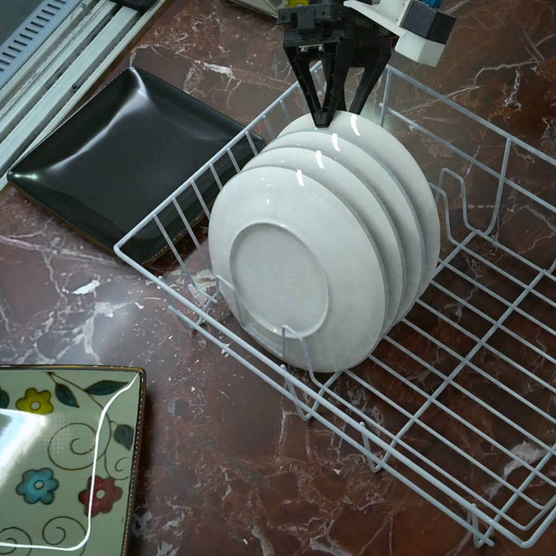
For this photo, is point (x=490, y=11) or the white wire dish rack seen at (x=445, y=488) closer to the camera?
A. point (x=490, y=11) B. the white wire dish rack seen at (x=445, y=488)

B. the white wire dish rack seen at (x=445, y=488)

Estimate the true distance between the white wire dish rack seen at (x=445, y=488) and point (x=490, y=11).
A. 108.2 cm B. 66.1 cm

B. 66.1 cm

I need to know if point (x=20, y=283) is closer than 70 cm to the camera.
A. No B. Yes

A. No

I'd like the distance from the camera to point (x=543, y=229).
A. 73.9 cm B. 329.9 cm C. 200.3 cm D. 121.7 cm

D. 121.7 cm

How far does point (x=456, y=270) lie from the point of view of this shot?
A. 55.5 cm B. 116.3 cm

B. 116.3 cm

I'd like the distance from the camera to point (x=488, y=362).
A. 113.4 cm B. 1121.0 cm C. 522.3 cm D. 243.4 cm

A. 113.4 cm

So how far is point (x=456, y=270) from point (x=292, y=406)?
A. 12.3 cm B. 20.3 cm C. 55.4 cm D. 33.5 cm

B. 20.3 cm

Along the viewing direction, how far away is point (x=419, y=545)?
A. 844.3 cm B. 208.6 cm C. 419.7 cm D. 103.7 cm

D. 103.7 cm

